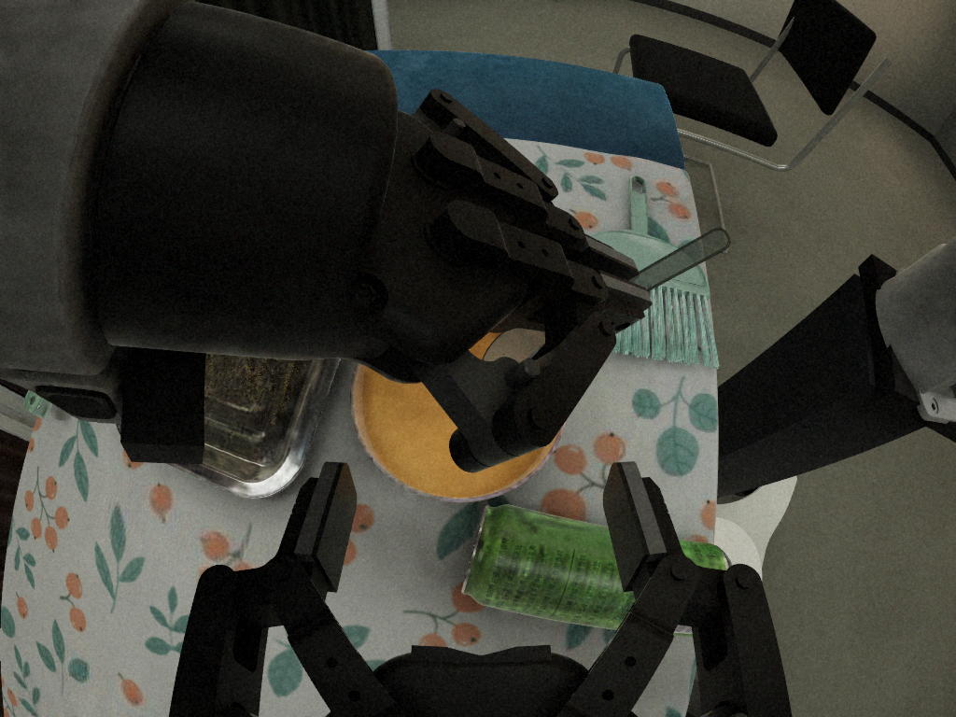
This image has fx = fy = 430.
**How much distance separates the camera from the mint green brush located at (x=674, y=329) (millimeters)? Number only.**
300

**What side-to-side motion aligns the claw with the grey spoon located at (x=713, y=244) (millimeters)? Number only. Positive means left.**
-91

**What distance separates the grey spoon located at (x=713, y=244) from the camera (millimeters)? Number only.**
144

